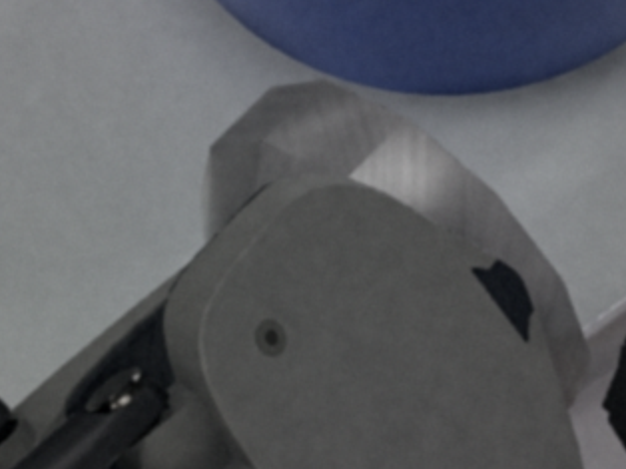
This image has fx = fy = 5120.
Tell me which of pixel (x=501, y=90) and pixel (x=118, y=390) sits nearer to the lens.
Pixel (x=118, y=390)
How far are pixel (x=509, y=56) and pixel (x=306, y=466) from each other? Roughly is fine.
36 cm
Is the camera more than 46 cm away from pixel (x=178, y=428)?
Yes
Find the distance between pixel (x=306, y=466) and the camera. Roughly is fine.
60 cm
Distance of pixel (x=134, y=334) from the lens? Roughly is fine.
67 cm
